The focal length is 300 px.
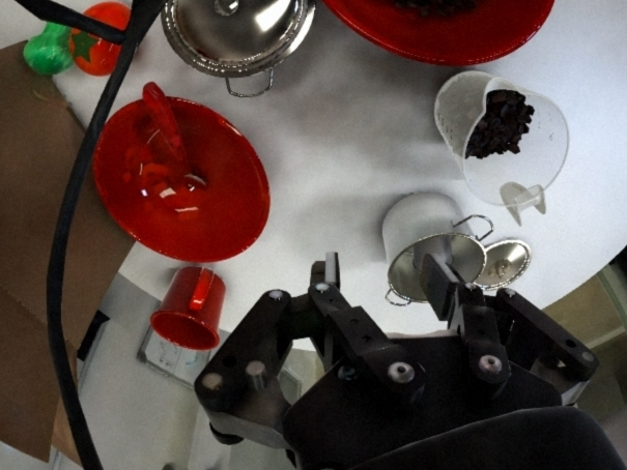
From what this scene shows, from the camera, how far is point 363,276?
1.193 ft

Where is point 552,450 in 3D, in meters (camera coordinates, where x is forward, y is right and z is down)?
(0.024, 0.033, 0.030)

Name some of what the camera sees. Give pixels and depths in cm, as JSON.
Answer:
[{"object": "clear container", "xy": [453, 117], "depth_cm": 17.2}, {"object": "steel pot", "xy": [405, 222], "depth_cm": 25.9}, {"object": "red mug", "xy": [192, 301], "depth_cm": 30.2}]

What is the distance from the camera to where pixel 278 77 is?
21.3cm

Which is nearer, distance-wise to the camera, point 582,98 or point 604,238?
point 582,98

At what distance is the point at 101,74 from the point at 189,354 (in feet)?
3.98

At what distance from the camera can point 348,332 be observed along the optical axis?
0.09 m

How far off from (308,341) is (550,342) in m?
0.43

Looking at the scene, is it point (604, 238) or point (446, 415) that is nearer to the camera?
point (446, 415)

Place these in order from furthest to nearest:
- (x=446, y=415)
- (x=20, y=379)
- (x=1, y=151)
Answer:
(x=1, y=151)
(x=20, y=379)
(x=446, y=415)

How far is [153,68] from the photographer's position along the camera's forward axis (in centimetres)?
20.3

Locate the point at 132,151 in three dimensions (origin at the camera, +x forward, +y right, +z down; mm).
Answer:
(233, -165, -78)

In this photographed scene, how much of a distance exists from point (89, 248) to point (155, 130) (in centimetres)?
12.1

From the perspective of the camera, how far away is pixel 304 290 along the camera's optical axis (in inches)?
15.21

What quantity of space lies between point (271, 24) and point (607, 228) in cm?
47.6

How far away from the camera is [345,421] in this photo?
62 millimetres

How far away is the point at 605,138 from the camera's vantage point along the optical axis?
0.666ft

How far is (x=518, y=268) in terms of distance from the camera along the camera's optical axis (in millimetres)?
341
